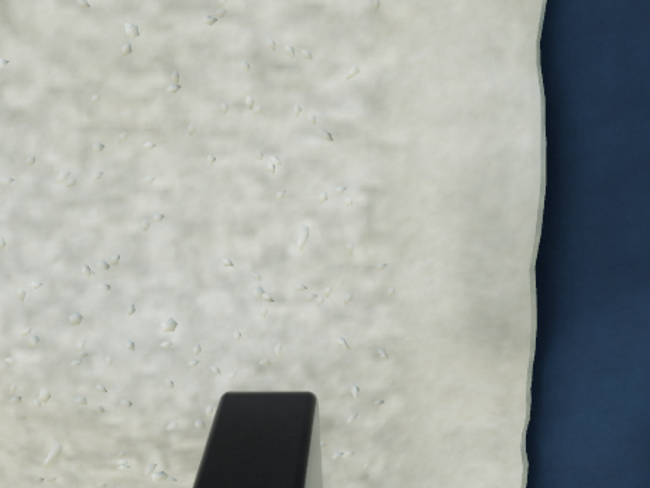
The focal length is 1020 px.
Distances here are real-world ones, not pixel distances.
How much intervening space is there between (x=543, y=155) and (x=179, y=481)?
0.172ft

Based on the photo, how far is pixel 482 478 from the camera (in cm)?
11.3

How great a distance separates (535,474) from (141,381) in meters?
0.05

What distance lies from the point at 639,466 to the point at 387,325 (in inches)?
1.39

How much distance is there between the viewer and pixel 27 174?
0.10m

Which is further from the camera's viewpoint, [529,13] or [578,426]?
[578,426]

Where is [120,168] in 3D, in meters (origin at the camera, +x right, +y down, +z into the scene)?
(-0.020, -0.007, 0.101)

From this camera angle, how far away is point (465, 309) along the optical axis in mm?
104

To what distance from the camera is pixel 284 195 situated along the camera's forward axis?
0.329 ft

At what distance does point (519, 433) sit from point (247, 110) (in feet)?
0.15

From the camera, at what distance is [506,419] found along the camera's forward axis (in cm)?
10.9

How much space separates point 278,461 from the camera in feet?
0.22

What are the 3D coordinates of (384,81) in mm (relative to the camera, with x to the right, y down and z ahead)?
(6, -15, 96)

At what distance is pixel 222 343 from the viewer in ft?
0.35

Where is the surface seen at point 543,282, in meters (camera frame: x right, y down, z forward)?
(0.023, 0.004, 0.106)

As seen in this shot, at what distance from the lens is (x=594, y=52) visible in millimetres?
96

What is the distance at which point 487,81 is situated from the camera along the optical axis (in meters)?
0.10

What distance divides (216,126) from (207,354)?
2.4 cm
